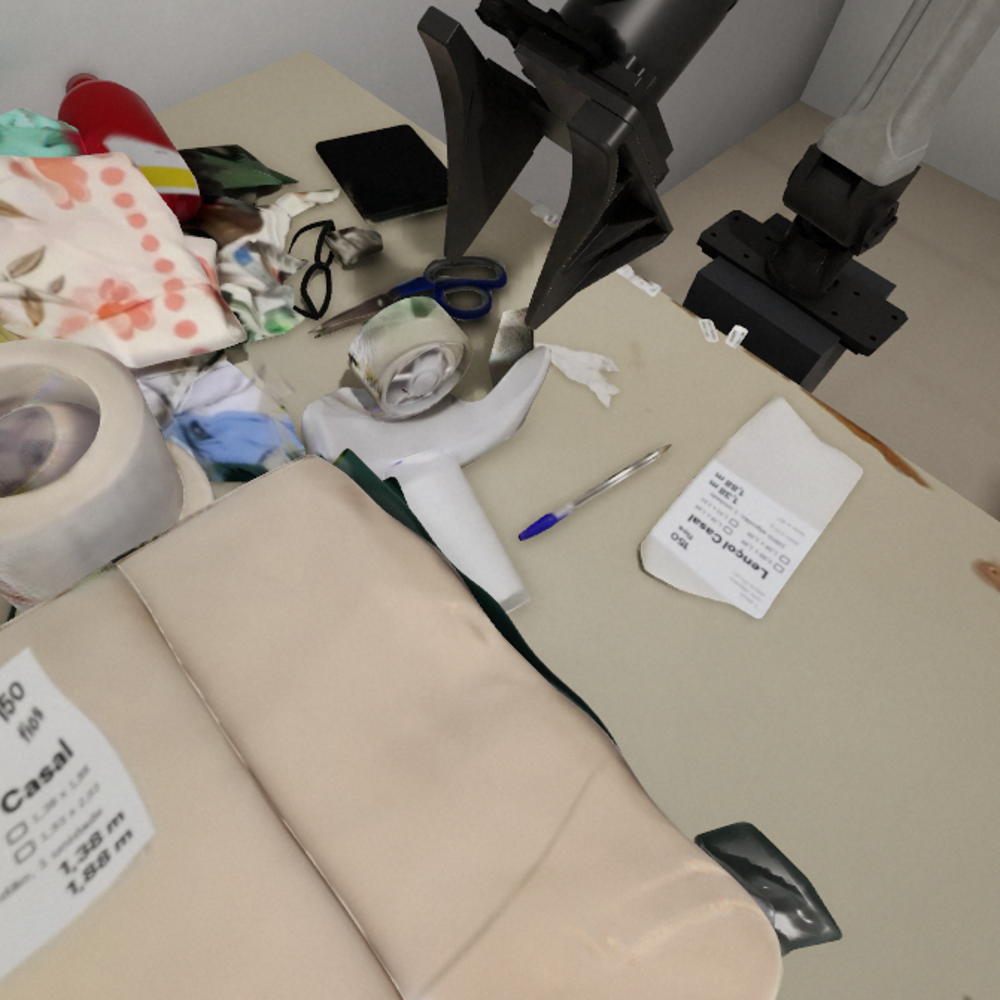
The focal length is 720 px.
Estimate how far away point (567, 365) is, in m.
0.63
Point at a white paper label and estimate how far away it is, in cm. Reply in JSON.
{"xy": [795, 485], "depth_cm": 57.2}
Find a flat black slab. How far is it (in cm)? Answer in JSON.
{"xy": [374, 176], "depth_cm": 75.1}
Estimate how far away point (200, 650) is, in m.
0.31
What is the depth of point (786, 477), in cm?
57.6
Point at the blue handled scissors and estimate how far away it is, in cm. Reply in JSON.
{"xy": [345, 318], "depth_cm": 64.3}
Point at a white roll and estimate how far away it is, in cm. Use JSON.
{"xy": [63, 532], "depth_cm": 33.9}
